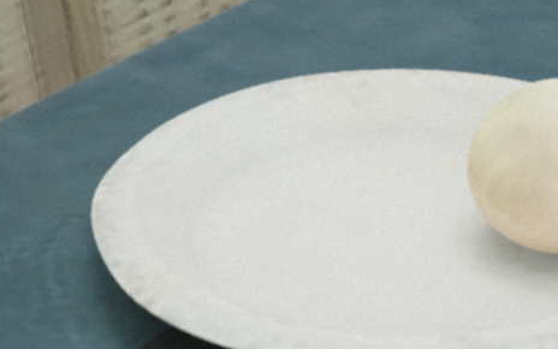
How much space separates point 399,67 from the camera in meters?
0.568

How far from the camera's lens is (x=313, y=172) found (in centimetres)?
48.0

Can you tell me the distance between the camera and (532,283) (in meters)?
0.404

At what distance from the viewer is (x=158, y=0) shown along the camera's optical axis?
3.265 feet

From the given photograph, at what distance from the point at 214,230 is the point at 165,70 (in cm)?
15.5

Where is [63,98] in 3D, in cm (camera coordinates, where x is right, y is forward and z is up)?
(-9.3, 56.3, 3.3)

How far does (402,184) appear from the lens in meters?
0.468

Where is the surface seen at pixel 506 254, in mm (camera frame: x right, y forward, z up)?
(76, 421, -26)

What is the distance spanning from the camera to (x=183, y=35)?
617mm

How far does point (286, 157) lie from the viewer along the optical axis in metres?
0.492

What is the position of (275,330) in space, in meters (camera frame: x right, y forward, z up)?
(-0.001, 0.358, -0.044)

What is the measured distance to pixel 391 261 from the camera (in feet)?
1.379

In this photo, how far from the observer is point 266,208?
0.457 metres

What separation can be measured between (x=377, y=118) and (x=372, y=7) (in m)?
0.141

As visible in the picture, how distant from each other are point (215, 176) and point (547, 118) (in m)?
0.135
